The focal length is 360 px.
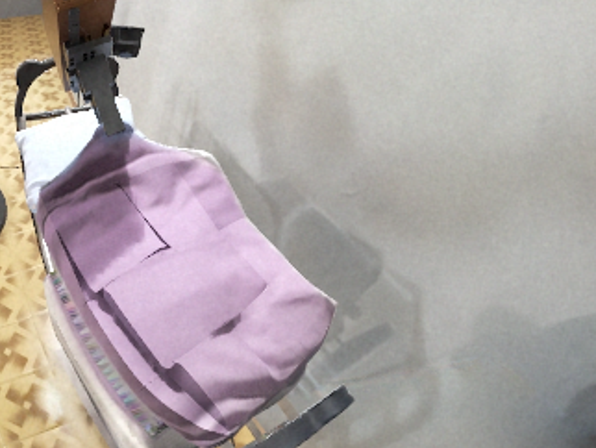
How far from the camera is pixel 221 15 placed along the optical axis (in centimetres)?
51.3

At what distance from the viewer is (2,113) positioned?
1.189 m

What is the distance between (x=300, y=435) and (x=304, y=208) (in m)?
0.334

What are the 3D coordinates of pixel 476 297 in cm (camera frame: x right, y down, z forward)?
(19.4, 8.2, 35.1)

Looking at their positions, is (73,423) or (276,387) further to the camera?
(73,423)

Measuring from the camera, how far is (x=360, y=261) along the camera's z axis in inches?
18.07

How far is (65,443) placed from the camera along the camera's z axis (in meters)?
0.611

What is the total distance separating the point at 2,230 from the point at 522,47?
1333 millimetres

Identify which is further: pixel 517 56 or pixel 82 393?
pixel 82 393

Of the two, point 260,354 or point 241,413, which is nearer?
point 241,413

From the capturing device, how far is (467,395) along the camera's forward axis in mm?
386

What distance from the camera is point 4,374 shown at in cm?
63.5

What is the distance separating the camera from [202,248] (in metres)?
0.246

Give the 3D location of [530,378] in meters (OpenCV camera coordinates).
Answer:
(0.262, 0.177, 0.319)

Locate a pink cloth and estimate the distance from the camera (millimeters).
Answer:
(219,298), 228 millimeters

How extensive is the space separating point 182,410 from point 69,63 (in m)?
0.257

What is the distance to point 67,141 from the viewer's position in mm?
364

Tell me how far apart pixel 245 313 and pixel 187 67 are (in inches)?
22.02
